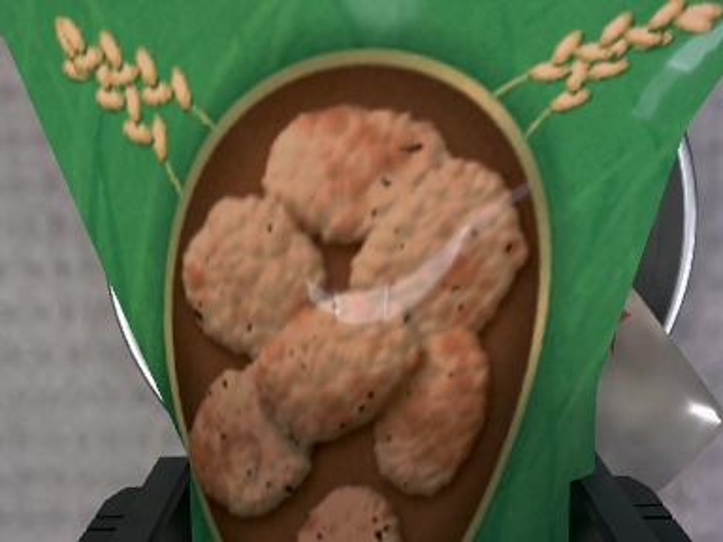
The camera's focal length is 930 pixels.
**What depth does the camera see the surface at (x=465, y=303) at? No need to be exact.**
The camera is 12 cm from the surface at (x=465, y=303).

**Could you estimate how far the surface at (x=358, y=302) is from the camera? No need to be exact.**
Somewhere near 11 cm.

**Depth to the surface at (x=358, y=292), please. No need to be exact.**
It's 11 cm away.

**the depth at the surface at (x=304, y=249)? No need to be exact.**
The surface at (x=304, y=249) sits about 11 cm away.

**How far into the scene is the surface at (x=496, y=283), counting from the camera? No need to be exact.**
Its depth is about 12 cm.

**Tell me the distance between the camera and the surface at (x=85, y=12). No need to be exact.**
Somewhere near 12 cm.

